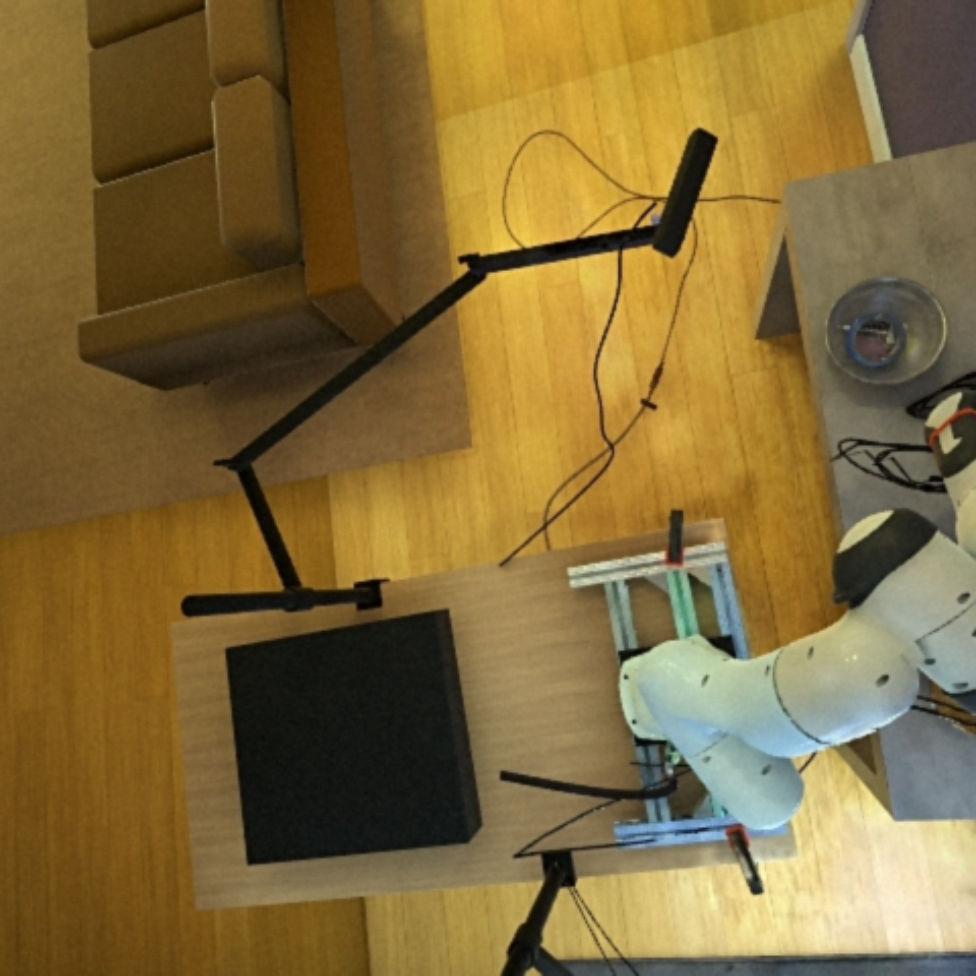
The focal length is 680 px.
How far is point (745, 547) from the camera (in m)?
1.993
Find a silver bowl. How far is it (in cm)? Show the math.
Location: (913, 295)
Edge pixels: (885, 276), (885, 384)
Size in the image = 384 - 276 = 108 px
Physical size ≈ 19.0 cm
Distance from the camera = focal length × physical size / size in the image = 680 × 19.0 / 108 = 119.6 cm
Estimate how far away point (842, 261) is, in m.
1.297
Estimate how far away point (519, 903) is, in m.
2.026
